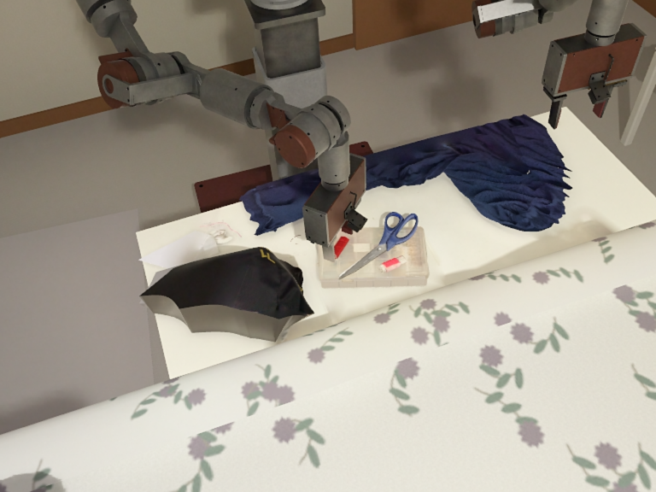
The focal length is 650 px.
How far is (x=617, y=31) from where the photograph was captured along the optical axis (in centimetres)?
103.2

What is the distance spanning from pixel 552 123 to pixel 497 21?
240 mm

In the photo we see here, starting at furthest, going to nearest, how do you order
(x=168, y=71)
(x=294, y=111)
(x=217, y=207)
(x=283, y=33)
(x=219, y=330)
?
(x=217, y=207)
(x=283, y=33)
(x=219, y=330)
(x=168, y=71)
(x=294, y=111)

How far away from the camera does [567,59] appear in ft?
3.441

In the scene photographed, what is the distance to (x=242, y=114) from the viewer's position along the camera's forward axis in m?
1.010

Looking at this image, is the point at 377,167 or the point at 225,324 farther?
the point at 377,167

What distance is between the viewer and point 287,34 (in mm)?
1351

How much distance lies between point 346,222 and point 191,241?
0.320 m

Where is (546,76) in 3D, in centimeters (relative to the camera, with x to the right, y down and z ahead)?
(37.4, -29.1, 110.8)

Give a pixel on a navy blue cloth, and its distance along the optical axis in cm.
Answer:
[489,175], 134.0 cm

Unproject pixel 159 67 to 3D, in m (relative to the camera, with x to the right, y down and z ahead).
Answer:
(-0.277, -0.293, 1.060)

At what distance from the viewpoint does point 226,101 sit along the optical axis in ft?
3.352

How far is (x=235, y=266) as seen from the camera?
44.73 inches

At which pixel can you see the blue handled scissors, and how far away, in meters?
[388, 237], 1.229 meters

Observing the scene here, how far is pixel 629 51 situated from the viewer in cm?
107.6

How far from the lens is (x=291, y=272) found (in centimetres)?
119.8

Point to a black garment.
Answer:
(246, 300)

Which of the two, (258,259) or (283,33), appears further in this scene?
(283,33)

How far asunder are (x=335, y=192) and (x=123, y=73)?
15.18 inches

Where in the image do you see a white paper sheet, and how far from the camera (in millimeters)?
(197,245), 1292 millimeters

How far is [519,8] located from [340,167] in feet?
1.684
